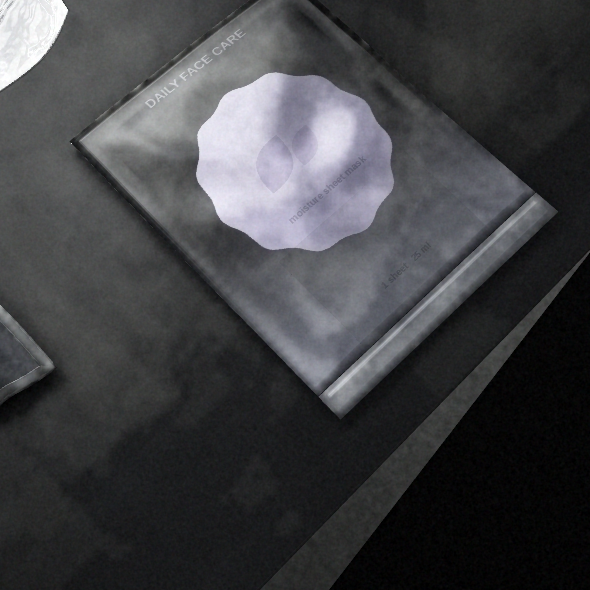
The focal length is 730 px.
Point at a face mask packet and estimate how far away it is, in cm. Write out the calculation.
Pixel: (359, 175)
Opposite edges: (186, 48), (425, 294)
Apparent size = √((425 - 186)² + (294 - 48)²) = 343 px
Real size ≈ 15.7 cm
Distance = focal length · real size / apparent size = 730 · 15.7 / 343 = 33.4 cm
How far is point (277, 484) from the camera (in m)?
0.290
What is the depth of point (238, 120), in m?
0.327
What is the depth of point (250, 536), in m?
0.285
